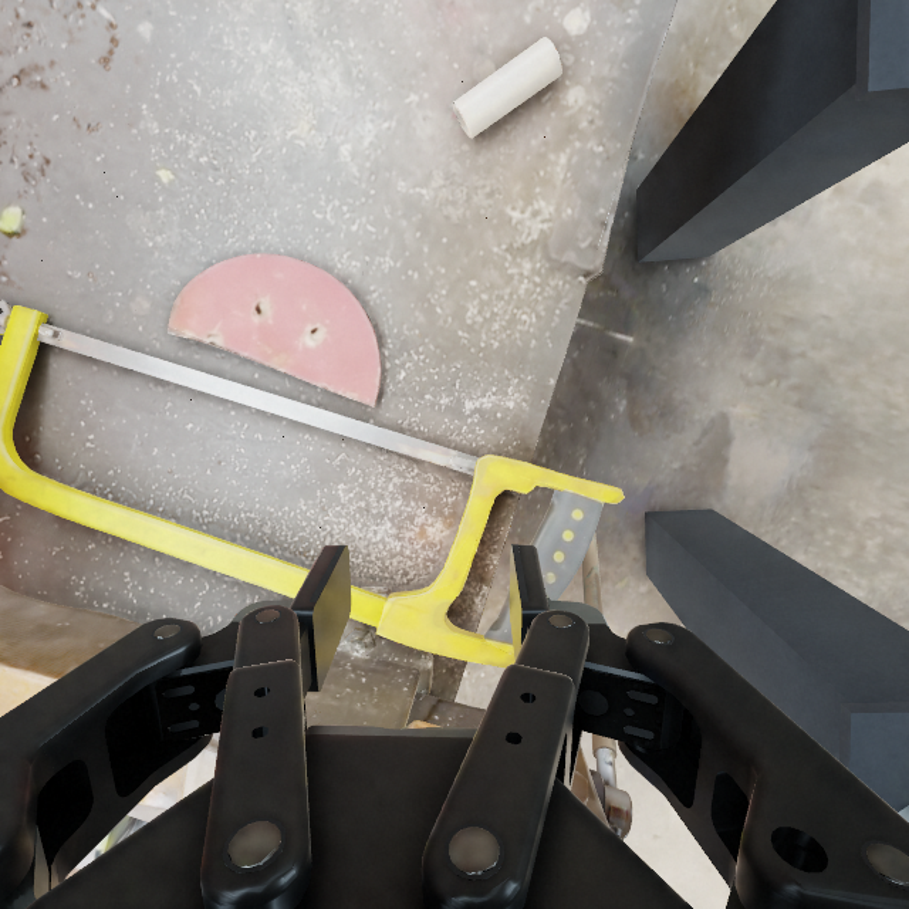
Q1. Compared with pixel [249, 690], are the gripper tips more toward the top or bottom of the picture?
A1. top

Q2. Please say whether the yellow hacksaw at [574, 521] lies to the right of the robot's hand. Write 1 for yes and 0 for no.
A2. 1

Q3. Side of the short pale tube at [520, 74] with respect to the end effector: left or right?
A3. right

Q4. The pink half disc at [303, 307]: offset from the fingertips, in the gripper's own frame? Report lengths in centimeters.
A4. left 10.0 centimeters; up 7.1 centimeters; forward 23.2 centimeters

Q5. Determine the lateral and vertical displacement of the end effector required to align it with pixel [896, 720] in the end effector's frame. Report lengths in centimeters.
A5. right 29.4 centimeters; down 19.2 centimeters

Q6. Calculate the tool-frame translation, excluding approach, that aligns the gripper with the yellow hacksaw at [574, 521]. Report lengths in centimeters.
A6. right 7.7 centimeters; down 5.9 centimeters

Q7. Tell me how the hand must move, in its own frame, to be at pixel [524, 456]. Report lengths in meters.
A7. right 0.047 meters; down 0.025 meters; forward 0.219 meters

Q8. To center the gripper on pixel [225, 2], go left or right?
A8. left

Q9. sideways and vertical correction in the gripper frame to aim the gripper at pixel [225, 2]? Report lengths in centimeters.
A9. left 14.6 centimeters; up 25.7 centimeters

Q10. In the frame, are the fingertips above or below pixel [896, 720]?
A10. above

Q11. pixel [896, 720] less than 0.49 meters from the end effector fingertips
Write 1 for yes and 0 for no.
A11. 1

